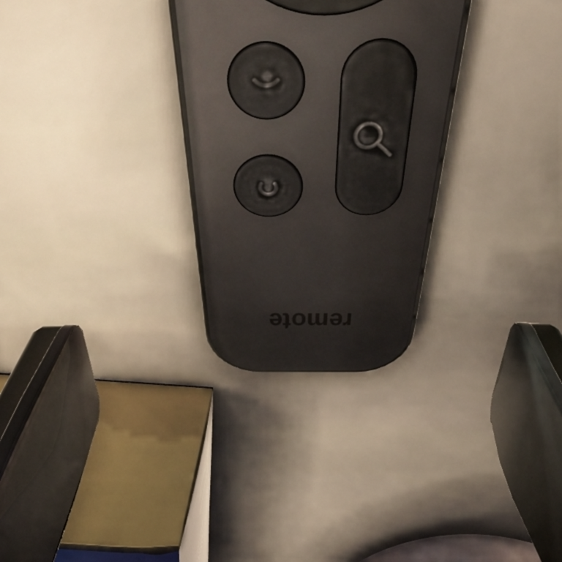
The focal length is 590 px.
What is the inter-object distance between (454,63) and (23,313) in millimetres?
108

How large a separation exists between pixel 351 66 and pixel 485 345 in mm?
80

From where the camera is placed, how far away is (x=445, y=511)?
0.615ft

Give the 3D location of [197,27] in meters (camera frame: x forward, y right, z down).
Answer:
(0.093, -0.013, -0.040)

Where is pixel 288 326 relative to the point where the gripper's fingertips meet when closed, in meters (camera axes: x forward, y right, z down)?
(0.025, -0.001, -0.001)

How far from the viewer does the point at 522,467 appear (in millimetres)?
88

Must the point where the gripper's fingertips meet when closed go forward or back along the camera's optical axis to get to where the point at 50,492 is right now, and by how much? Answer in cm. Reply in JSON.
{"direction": "back", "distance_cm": 2.4}

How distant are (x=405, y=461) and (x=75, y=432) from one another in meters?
0.11

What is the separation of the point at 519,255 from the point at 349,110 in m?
0.05

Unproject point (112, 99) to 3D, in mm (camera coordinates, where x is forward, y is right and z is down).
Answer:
(108, -31, -33)

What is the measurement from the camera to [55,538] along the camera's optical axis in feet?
0.27

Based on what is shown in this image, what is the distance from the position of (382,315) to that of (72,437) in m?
0.07

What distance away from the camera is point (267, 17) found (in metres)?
0.09

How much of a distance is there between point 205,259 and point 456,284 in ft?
0.19

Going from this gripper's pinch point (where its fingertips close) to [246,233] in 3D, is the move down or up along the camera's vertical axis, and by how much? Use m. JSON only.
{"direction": "up", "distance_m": 0.020}

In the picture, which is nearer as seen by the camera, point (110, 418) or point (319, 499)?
point (110, 418)

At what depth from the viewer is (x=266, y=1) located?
0.09m

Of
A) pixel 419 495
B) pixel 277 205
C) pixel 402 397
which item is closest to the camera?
pixel 277 205

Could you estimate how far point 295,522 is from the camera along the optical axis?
19.2 cm

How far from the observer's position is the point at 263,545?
201 millimetres

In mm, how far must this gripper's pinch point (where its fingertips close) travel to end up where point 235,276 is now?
24

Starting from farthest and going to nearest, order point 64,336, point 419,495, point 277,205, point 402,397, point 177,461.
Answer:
point 419,495
point 402,397
point 177,461
point 277,205
point 64,336

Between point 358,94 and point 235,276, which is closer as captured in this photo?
point 358,94

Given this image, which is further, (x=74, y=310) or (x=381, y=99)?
(x=74, y=310)

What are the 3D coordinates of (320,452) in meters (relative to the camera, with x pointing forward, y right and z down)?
(0.170, 0.012, 0.050)

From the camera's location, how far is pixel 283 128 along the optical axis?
0.10m

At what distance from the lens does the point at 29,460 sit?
0.07 meters
